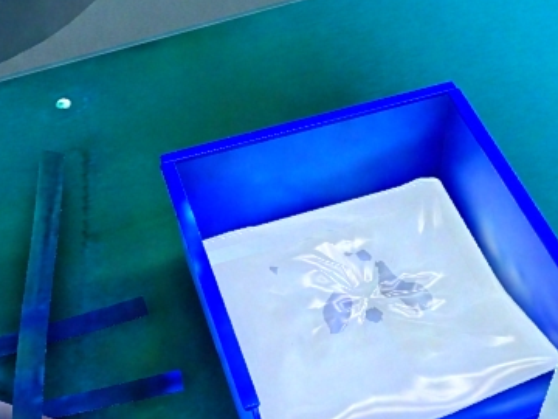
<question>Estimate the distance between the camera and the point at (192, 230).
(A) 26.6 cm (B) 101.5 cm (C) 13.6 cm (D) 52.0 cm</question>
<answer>(A)</answer>
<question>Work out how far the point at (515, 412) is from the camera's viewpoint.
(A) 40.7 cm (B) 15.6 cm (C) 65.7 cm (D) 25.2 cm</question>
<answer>(D)</answer>
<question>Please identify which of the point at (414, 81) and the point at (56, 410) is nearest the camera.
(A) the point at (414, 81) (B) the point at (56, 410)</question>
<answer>(B)</answer>
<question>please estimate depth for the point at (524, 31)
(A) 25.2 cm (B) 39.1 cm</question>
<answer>(B)</answer>
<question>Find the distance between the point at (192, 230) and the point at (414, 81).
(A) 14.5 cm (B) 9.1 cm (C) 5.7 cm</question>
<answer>(A)</answer>
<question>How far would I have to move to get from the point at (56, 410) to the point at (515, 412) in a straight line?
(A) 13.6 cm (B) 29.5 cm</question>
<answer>(A)</answer>
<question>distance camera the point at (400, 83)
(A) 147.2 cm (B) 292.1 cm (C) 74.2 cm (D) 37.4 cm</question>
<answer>(D)</answer>
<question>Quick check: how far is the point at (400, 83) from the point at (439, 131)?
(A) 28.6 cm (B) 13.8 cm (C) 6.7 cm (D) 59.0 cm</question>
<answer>(C)</answer>
